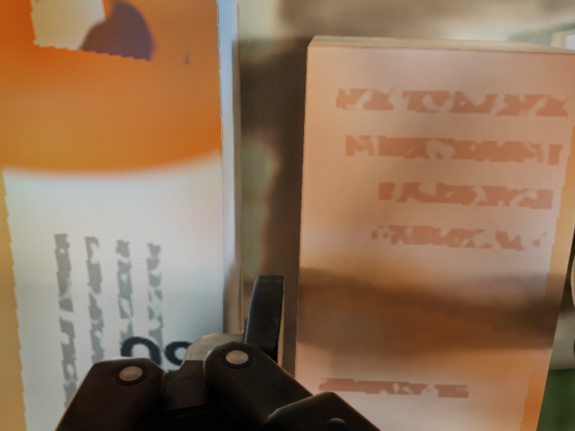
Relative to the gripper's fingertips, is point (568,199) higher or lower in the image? higher
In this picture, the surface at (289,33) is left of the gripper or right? left
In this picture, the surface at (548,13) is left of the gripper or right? right
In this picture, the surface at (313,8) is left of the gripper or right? left
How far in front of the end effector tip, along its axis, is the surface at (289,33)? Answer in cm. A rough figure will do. 6
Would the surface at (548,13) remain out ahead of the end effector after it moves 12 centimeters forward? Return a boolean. false
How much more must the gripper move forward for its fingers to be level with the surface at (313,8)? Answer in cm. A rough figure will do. 6
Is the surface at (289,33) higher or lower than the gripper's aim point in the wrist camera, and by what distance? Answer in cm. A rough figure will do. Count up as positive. +6
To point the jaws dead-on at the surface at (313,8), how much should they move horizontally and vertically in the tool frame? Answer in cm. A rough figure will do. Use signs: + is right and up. -3, +7
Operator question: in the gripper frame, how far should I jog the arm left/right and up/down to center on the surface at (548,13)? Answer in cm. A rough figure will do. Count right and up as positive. +5, +7
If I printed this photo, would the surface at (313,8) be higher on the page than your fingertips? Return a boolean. true
